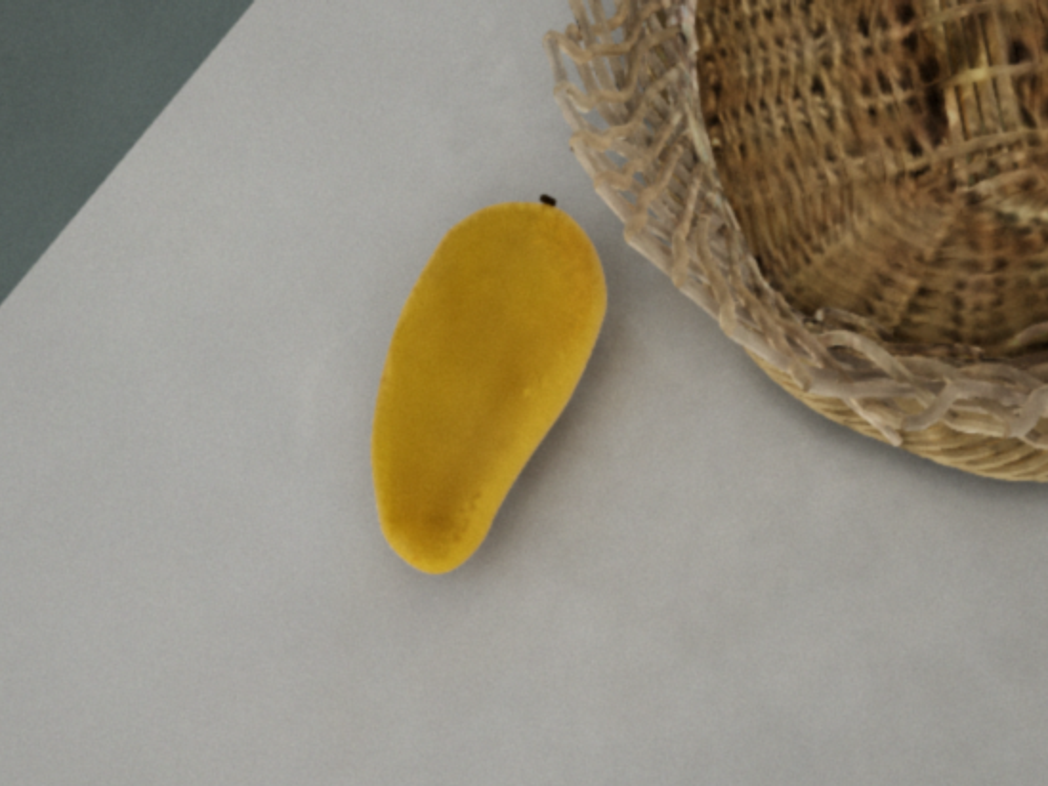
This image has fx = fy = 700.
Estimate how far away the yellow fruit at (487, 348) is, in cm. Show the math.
Real size ~ 12.1 cm
Opposite edges: (390, 545), (558, 207)
Apparent size = sqrt((558 - 390)**2 + (545 - 207)**2) = 377 px
Depth = focal length * real size / apparent size = 700 * 12.1 / 377 = 22.5 cm
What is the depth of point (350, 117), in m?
0.320
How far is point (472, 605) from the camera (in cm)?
25.1
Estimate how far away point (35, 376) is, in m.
0.353
